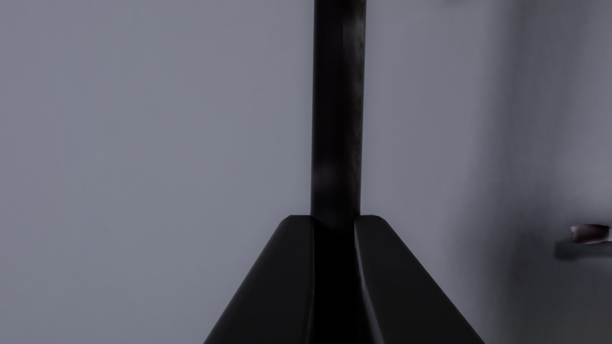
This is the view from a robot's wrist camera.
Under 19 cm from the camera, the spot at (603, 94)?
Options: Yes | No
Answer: Yes
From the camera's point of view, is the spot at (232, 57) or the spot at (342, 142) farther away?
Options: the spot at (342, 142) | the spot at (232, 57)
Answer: the spot at (232, 57)
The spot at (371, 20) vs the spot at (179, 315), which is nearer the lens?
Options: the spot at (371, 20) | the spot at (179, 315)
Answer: the spot at (371, 20)
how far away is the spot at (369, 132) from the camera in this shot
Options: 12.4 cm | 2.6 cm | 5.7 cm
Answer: 12.4 cm
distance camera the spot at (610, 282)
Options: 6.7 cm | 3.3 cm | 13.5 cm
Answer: 13.5 cm
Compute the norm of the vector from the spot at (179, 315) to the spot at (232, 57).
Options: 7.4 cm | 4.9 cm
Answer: 4.9 cm
